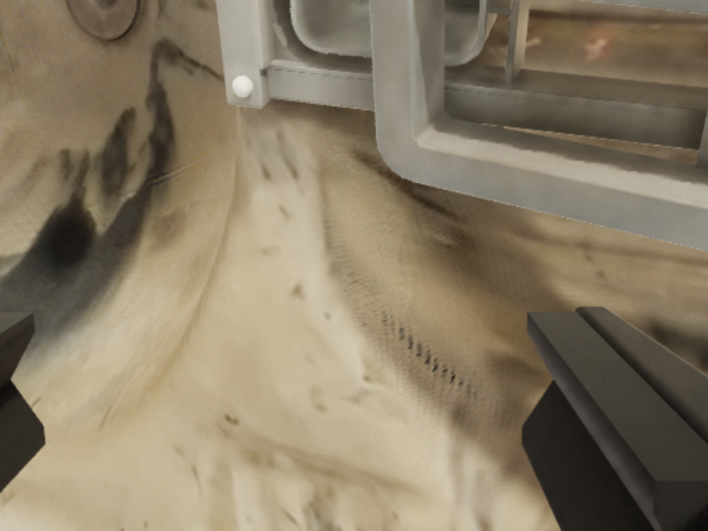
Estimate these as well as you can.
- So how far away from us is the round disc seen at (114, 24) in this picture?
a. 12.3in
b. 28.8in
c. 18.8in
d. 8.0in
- c
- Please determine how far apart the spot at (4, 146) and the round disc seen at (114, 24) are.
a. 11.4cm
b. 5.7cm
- a
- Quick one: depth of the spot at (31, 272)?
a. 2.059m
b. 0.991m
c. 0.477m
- c
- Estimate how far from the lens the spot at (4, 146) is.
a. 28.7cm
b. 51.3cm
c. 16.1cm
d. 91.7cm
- b
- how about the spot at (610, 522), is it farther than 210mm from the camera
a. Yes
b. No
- b
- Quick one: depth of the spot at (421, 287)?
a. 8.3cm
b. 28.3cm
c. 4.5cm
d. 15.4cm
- b
